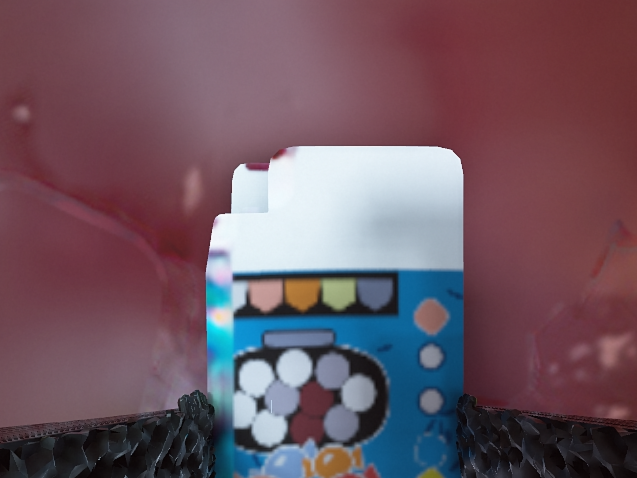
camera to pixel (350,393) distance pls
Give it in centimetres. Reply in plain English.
I'd estimate 8.1 centimetres.
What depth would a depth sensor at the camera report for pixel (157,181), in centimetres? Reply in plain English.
About 12.0 centimetres.
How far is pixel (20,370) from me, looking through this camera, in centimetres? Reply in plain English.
Around 12.0 centimetres.
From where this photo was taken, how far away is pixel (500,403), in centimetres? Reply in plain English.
12.1 centimetres.
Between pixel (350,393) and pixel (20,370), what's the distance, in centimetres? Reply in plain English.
Approximately 11.6 centimetres.
